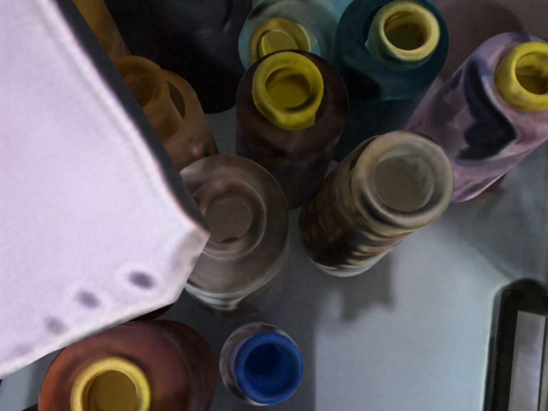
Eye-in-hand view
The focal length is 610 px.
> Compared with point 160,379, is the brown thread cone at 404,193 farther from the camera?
yes
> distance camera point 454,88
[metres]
0.231 metres
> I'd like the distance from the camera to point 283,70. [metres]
0.212 metres
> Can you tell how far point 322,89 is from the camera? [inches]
8.0 inches
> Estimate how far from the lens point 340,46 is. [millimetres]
219 millimetres
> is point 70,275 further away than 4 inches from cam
yes
